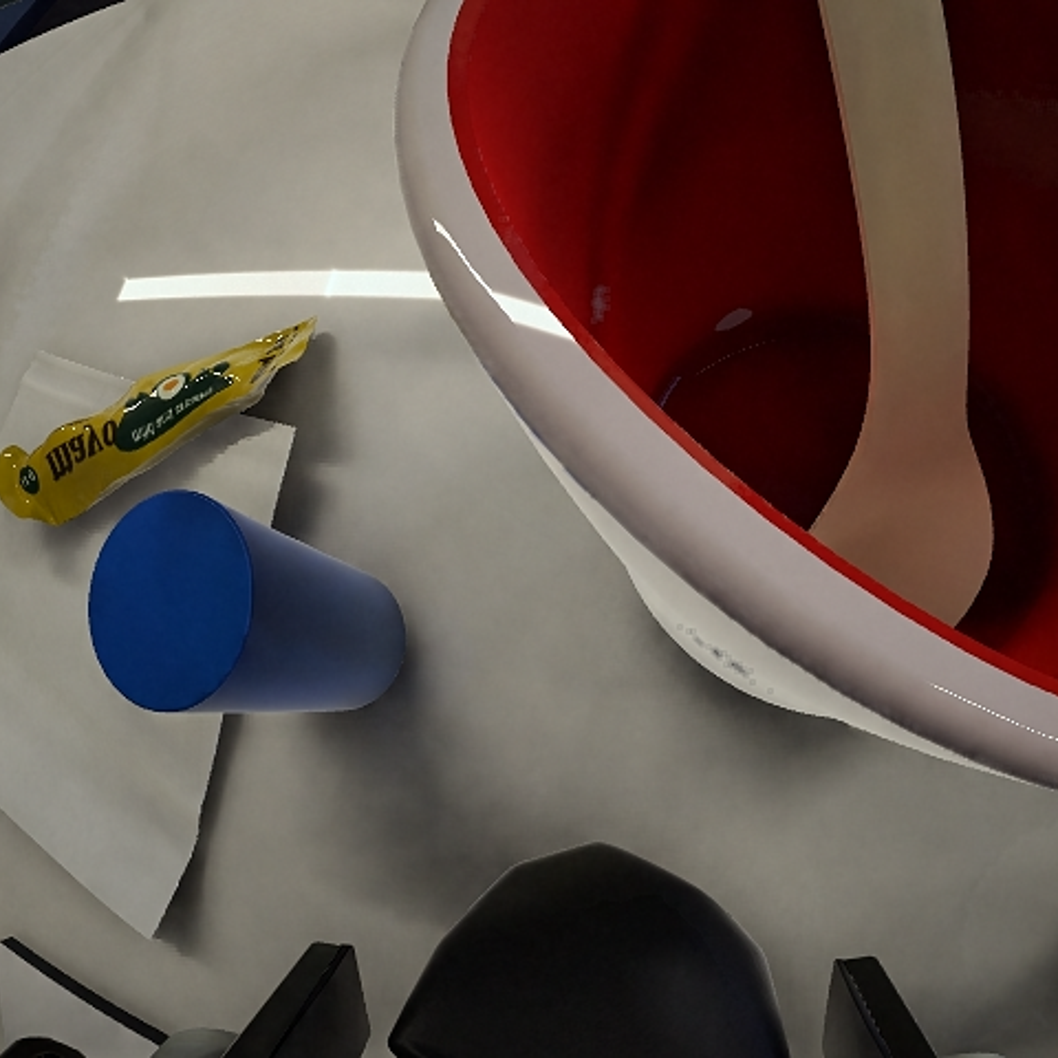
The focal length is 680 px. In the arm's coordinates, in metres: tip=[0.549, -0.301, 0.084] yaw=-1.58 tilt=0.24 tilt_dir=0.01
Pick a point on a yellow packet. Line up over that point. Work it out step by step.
Yellow packet: pixel (162, 411)
Where the gripper would land: (598, 945)
Error right in the picture: about -0.100 m
Error up in the picture: about 0.109 m
Picture right, in the arm's axes = (cos(yaw), sin(yaw)) = (cos(-1.58), sin(-1.58)) = (-0.009, -1.000)
Picture up, in the arm's axes = (-sin(yaw), cos(yaw)) = (1.000, -0.009)
Move = error right * picture right + error up * picture up = -0.100 * (-0.009, -1.000) + 0.109 * (1.000, -0.009) = (0.110, 0.099) m
Target = tip + move = (0.549, -0.301) + (0.110, 0.099) = (0.659, -0.202) m
Distance to move = sqrt(0.110^2 + 0.099^2) = 0.148 m
Lined up before the move (within 0.02 m)? 0.148 >= 0.02, so no
